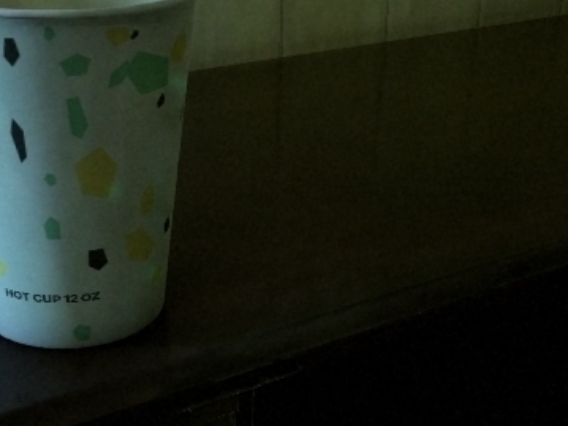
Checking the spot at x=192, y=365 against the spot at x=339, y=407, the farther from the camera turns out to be the spot at x=339, y=407.
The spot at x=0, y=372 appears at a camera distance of 33 cm.
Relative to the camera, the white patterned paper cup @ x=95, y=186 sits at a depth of 32 cm.
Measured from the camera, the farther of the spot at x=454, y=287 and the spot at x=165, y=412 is the spot at x=454, y=287.
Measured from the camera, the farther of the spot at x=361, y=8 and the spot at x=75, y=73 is the spot at x=361, y=8.
